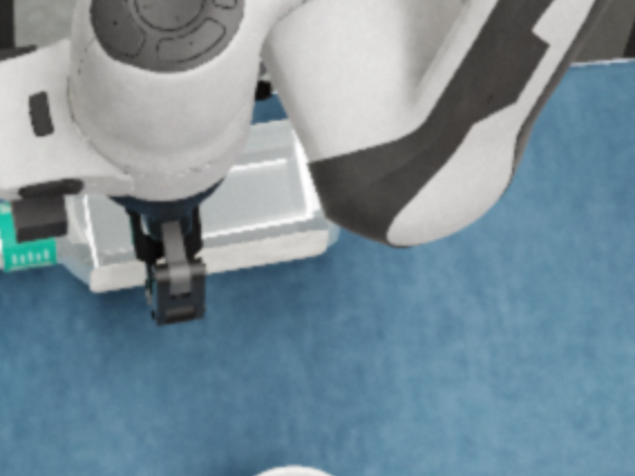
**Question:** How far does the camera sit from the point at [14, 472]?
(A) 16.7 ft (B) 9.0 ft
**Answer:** (B)

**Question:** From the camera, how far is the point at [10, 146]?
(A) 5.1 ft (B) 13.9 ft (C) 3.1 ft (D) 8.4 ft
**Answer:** (D)

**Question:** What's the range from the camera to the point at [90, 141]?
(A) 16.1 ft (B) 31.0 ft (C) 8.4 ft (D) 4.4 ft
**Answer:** (C)

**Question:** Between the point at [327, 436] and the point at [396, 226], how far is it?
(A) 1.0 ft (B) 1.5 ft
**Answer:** (A)

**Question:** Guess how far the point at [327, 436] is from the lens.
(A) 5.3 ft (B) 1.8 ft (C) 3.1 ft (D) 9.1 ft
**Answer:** (D)

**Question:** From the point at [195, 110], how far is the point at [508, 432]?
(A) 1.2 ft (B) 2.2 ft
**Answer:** (A)

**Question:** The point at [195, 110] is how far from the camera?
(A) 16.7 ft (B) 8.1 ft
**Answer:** (B)

